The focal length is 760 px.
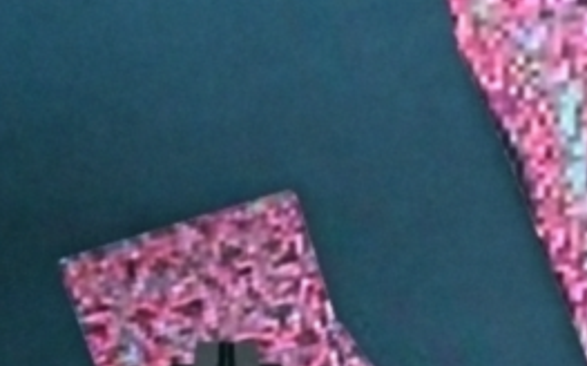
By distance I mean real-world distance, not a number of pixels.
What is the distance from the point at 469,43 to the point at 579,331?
11.2 centimetres

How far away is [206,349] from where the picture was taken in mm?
163

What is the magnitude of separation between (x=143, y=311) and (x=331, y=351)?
0.224 ft

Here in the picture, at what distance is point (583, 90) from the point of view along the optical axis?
0.254 m

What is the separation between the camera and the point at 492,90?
0.252 meters

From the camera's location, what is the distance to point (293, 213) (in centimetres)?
25.9

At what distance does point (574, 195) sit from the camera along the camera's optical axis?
0.265 meters

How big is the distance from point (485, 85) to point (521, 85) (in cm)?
1.1

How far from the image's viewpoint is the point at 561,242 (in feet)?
0.884

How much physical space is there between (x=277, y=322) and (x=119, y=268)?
2.31 inches

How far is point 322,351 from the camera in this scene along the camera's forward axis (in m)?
0.275

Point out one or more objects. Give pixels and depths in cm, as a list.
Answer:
- pink speckled card (126, 322): 26.5 cm

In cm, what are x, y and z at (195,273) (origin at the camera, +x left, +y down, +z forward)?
(3.5, 3.1, 26.2)

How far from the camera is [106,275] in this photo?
0.853ft

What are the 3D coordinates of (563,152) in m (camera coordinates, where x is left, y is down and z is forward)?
(-0.089, -0.010, 0.260)
